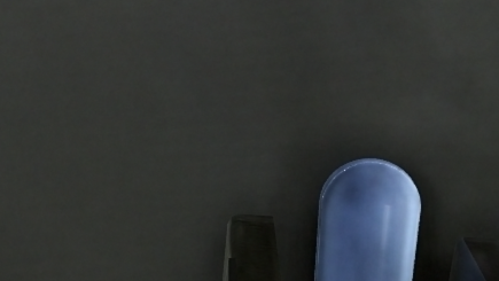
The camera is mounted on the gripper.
How much approach distance remains between the fingertips and the surface at 287,224?
-> 12mm
To center the surface at 287,224 on the gripper's axis, what sideways and vertical motion is required?
-> 10mm to the left, 4mm up
